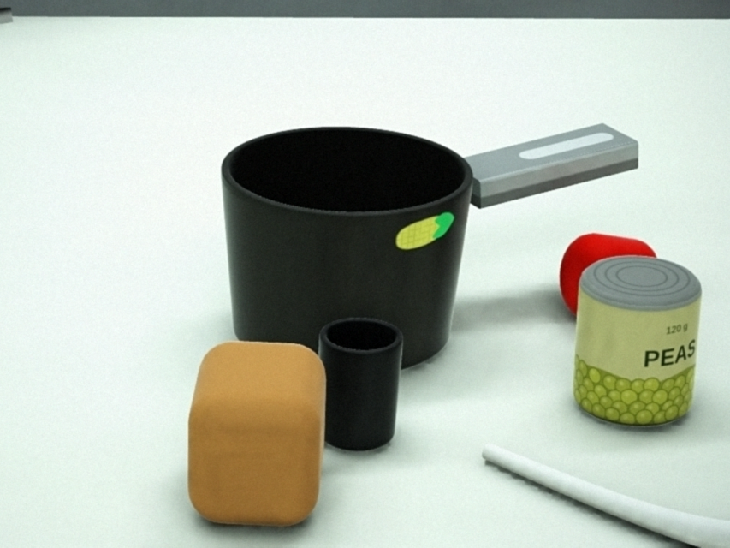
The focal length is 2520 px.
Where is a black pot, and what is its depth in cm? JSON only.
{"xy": [382, 245], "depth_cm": 92.0}
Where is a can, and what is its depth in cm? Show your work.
Location: (631, 294)
Endpoints: (631, 427), (642, 256)
Size in pixels = sqrt((642 - 631)**2 + (427 - 256)**2) = 171 px
True size ~ 6.4 cm
Distance from the camera = focal length * true size / size in pixels = 2520 * 6.4 / 171 = 94.3 cm
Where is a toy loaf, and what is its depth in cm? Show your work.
Location: (241, 397)
Endpoints: (251, 524), (260, 341)
Size in pixels = sqrt((260 - 251)**2 + (524 - 341)**2) = 183 px
True size ~ 6.5 cm
Distance from the camera = focal length * true size / size in pixels = 2520 * 6.5 / 183 = 89.5 cm
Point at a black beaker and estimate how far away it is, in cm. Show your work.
Location: (371, 381)
Endpoints: (360, 317), (360, 451)
Size in pixels = 451 - 317 = 134 px
True size ~ 4.8 cm
Distance from the camera = focal length * true size / size in pixels = 2520 * 4.8 / 134 = 90.3 cm
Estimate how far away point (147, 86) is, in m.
1.242
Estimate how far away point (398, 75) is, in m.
1.266
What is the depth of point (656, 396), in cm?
90.7
